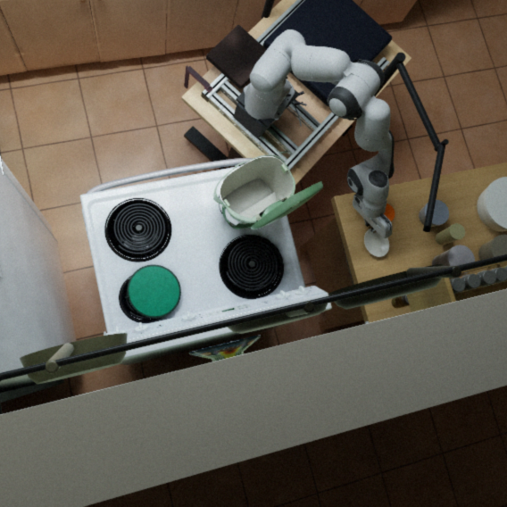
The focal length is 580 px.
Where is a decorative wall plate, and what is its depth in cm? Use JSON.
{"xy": [236, 344], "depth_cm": 157.4}
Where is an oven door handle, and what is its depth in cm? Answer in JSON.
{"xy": [105, 186], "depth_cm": 224.4}
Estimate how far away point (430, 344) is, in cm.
93.6
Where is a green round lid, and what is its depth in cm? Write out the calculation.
Location: (162, 289)
Edge pixels: (127, 284), (180, 297)
Size in pixels = sqrt((180 - 127)^2 + (297 - 284)^2) = 55 px
True size: about 19.4 cm
Distance = focal length * true size / size in pixels = 580 * 19.4 / 55 = 204.6 cm
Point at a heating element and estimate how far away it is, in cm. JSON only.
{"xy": [139, 227], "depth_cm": 216.0}
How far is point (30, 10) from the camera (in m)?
2.572
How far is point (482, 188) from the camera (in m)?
2.433
